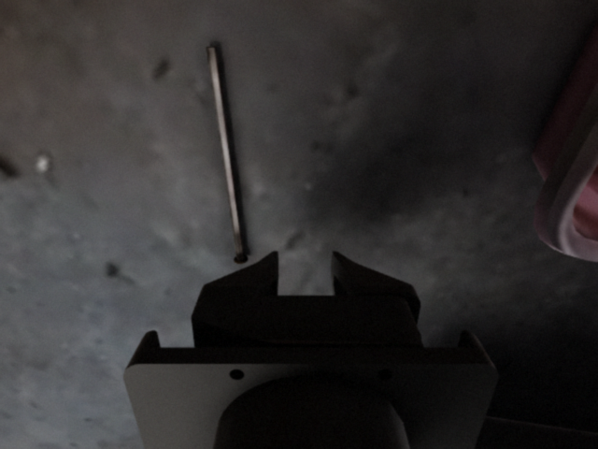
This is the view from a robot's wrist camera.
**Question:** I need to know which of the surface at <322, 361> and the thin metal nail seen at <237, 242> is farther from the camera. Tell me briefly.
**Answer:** The thin metal nail seen at <237, 242> lies farther out.

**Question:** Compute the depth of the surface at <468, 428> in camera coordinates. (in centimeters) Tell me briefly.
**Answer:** The camera is 10.8 cm from the surface at <468, 428>.

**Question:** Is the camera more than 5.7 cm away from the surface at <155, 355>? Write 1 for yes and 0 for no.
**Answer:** 1

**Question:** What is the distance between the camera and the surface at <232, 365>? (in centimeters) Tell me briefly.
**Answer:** About 9.7 cm from the camera.

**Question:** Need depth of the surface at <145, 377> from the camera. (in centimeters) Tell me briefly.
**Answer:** It's roughly 9.9 cm from the lens.

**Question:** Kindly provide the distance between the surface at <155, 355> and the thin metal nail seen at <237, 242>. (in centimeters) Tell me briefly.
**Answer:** Around 12.0 cm.

